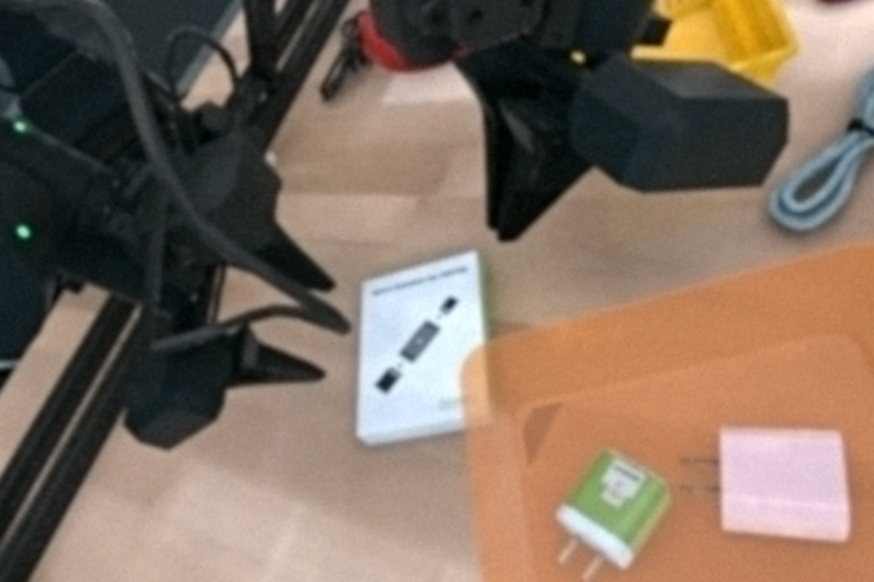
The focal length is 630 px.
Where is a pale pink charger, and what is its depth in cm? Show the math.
Location: (801, 467)
Edges: (763, 532), (766, 430)
Size in pixels = √((766 - 763)² + (532 - 430)²) = 102 px
Real size ≈ 4.2 cm
Distance from the camera = focal length × real size / size in pixels = 630 × 4.2 / 102 = 25.9 cm
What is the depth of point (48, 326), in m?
0.615
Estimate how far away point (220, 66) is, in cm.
71.6
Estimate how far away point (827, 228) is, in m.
0.326
